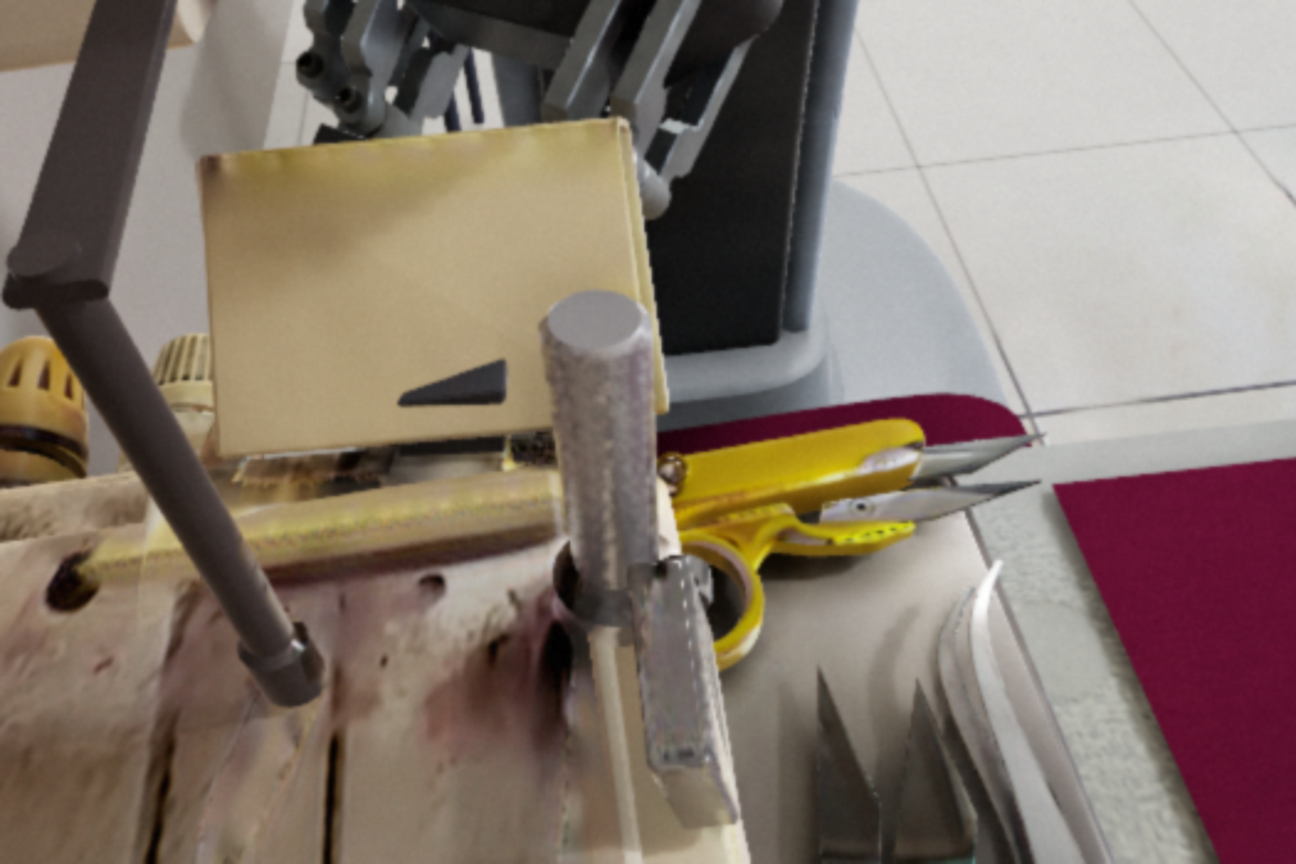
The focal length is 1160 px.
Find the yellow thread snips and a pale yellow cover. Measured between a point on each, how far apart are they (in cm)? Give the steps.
Yellow thread snips: pixel (731, 497), depth ≈ 23.6 cm
Pale yellow cover: pixel (420, 255), depth ≈ 14.1 cm
Difference across the image ≈ 6.9 cm
Depth difference = 23.6 - 14.1 = 9.5 cm
Straight-line distance = √(difference across the image² + depth difference²) = √(6.9² + 9.5²) = 11.7 cm
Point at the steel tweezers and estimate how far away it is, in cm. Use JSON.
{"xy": [1015, 788], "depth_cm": 19.4}
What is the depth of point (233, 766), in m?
0.116
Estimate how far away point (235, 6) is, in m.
1.624
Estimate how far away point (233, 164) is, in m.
0.142
